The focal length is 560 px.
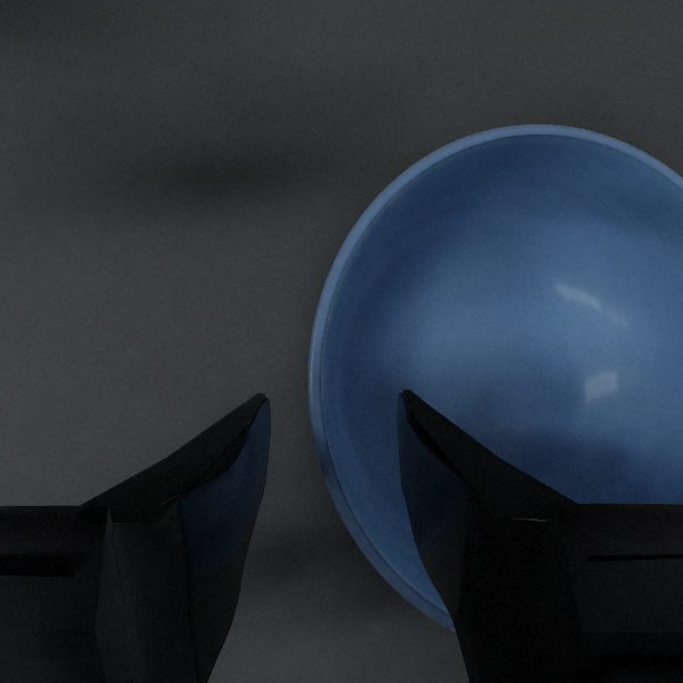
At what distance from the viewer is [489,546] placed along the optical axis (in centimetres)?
7.7

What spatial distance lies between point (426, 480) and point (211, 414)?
0.097 meters

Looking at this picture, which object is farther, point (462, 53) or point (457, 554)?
point (462, 53)

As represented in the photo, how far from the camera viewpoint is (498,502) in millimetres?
78

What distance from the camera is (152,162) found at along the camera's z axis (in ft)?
0.593

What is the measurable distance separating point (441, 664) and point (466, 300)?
124 millimetres

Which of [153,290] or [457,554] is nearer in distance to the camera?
[457,554]

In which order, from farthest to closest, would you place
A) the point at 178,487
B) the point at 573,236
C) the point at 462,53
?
the point at 462,53 → the point at 573,236 → the point at 178,487

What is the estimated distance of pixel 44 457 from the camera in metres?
0.167

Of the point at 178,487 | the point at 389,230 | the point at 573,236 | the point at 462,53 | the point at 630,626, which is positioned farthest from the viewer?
the point at 462,53

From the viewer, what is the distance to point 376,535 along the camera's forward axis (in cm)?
14.2

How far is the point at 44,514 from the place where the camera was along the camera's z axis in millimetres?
53

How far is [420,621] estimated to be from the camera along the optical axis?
186 mm

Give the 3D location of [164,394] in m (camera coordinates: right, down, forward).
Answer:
(-0.056, 0.017, 0.175)

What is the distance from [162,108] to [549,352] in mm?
155

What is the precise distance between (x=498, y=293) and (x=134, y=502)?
0.148 metres

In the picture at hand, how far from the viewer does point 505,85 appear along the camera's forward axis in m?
0.210

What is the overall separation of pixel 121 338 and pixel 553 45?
193 millimetres

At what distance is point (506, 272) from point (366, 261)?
6.0 cm

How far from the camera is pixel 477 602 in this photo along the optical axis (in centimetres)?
8.5

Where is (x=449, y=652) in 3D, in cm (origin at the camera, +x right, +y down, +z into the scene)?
(3.7, 10.5, 18.7)

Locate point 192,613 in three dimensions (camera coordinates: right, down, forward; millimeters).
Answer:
(-23, 42, 86)
